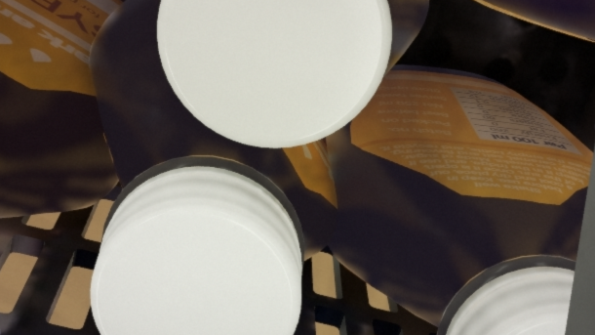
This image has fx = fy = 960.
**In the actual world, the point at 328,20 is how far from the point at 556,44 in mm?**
I get 196 millimeters.

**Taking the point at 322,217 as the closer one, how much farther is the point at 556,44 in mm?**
Approximately 95 millimeters.

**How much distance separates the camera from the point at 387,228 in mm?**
That's 225 millimeters.

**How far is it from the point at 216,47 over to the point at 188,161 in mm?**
roughly 33 millimeters

